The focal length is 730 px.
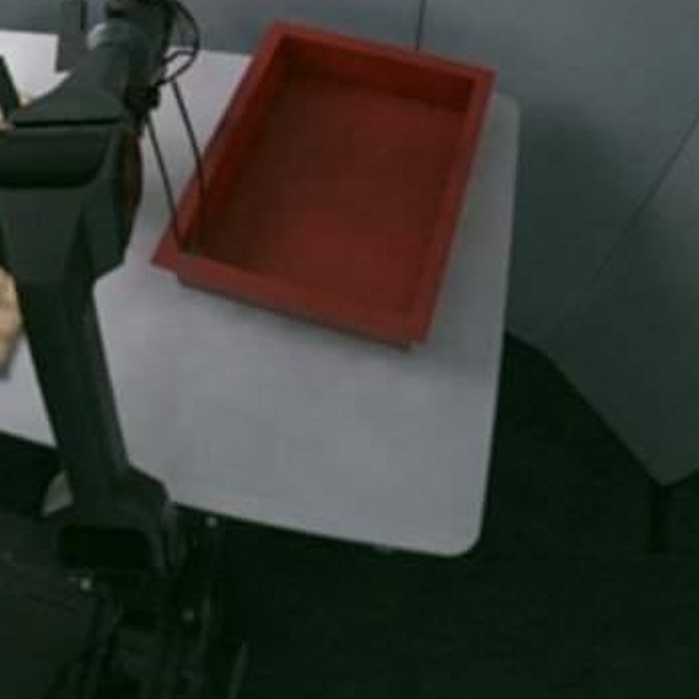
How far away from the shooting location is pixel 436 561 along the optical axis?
4.711 ft

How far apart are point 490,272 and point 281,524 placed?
0.37 meters

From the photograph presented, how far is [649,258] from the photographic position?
3.532 feet

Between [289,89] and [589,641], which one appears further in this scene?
[589,641]

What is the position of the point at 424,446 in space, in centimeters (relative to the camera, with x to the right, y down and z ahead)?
(7.7, 10.2, 75.8)

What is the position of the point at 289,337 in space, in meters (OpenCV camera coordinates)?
(-0.066, -0.013, 0.799)

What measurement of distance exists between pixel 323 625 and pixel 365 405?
0.79 m

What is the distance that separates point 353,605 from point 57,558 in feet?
3.19

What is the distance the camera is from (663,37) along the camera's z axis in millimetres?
743

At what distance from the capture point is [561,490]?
148.7cm

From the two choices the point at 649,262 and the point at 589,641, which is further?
the point at 589,641

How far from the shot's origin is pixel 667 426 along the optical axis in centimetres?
131.9

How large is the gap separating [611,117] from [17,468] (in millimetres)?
1359

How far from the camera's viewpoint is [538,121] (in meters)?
0.99

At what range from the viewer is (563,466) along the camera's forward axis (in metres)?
1.51

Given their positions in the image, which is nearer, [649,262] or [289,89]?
[289,89]

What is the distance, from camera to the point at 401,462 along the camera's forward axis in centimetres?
75.2
